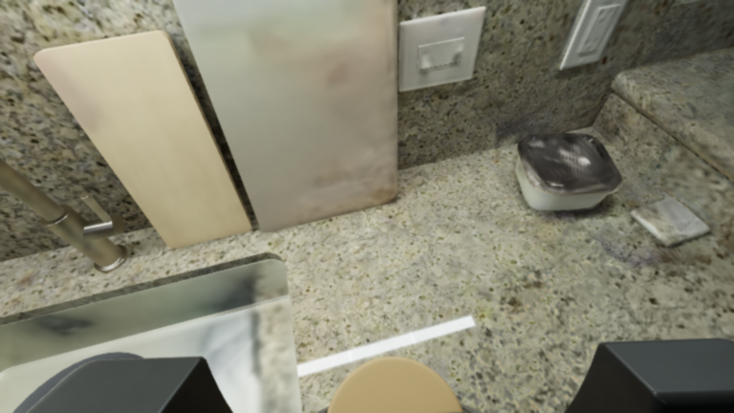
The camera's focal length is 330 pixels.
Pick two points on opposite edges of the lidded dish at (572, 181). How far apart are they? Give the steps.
Real size ≈ 13.3 cm
Edge pixels: (569, 133), (569, 210)
Size in the image = 210 - 133 = 77 px
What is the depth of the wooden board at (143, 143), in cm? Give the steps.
Real size ≈ 30.4 cm
Edge pixels: (98, 40), (188, 245)
Size in the image = sqrt((188 - 98)^2 + (245 - 40)^2) = 224 px
Depth = focal length * real size / size in the image = 330 * 30.4 / 224 = 44.8 cm
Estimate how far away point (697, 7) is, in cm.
52.3
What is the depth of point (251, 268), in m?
0.557
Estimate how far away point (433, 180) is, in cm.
61.1
